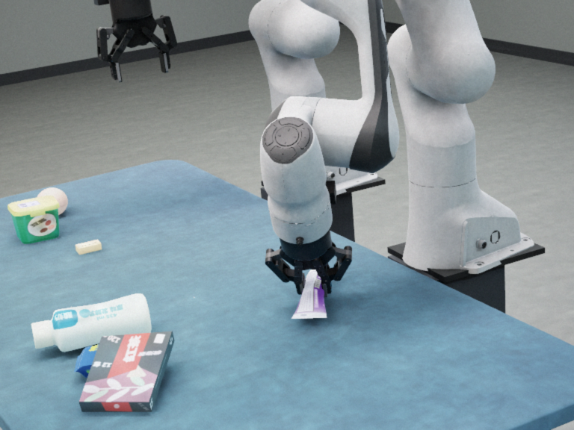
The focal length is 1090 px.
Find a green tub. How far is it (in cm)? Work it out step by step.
Location: (39, 231)
Endpoints: (15, 229), (58, 224)
Size in pixels = sqrt((58 - 15)**2 + (229 - 224)**2) = 43 px
Real size ~ 8.1 cm
Depth = focal length * real size / size in pixels = 1090 * 8.1 / 43 = 205.3 cm
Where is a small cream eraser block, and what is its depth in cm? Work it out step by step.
Location: (84, 247)
Endpoints: (76, 249), (101, 244)
Size in pixels = sqrt((101 - 76)**2 + (249 - 244)**2) = 25 px
Real size ~ 4.7 cm
Depth = focal length * real size / size in pixels = 1090 * 4.7 / 25 = 204.9 cm
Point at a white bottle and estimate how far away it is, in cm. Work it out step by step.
Location: (88, 319)
Endpoints: (51, 332), (149, 312)
Size in pixels = sqrt((149 - 51)**2 + (332 - 312)**2) = 100 px
Real size ~ 14.3 cm
Depth = focal length * real size / size in pixels = 1090 * 14.3 / 100 = 155.9 cm
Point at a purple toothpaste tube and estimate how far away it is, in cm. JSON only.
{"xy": [310, 295], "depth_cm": 165.0}
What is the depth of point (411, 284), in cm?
173.5
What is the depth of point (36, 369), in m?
1.56
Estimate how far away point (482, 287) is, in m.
1.79
